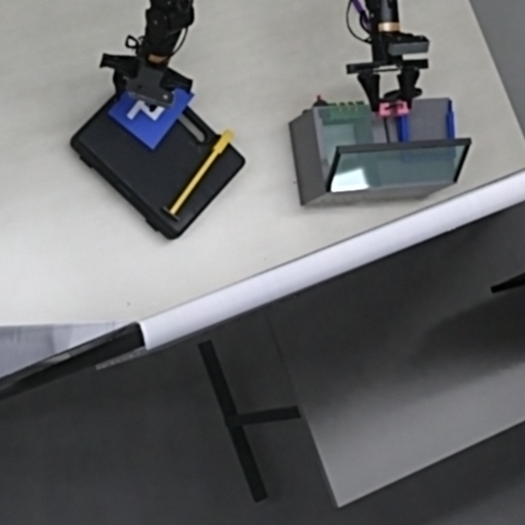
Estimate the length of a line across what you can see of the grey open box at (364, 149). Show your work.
Actual span ≈ 32.1 cm
Edges: (294, 160), (454, 136)
Apparent span = √((454 - 294)² + (160 - 136)²) = 162 px
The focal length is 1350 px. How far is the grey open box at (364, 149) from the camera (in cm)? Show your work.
Depth = focal length · actual span / apparent span = 1350 · 32.1 / 162 = 267.5 cm
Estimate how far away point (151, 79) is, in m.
2.287
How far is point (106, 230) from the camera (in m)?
2.490
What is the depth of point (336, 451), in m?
2.586
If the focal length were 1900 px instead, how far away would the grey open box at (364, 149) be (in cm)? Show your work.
Depth = focal length · actual span / apparent span = 1900 · 32.1 / 162 = 376.5 cm
